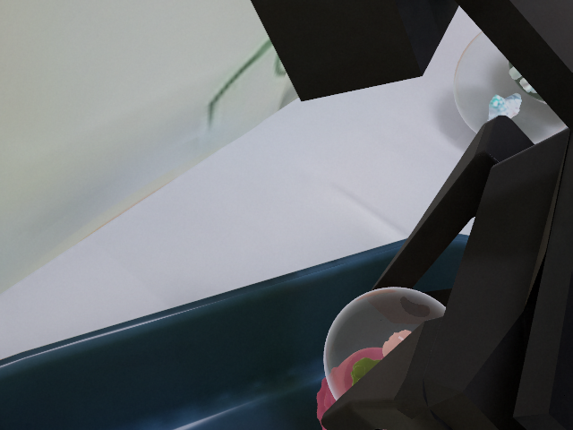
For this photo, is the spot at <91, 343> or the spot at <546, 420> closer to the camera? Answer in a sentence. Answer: The spot at <546, 420> is nearer the lens.
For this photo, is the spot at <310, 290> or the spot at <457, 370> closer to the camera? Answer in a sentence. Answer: The spot at <457, 370> is nearer the lens.
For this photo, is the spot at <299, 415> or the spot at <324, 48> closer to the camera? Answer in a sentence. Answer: The spot at <324, 48> is nearer the lens.
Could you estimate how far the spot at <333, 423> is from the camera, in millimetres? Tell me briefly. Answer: Roughly 169 millimeters from the viewpoint.
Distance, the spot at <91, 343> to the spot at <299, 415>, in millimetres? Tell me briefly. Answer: 97 millimeters or so.
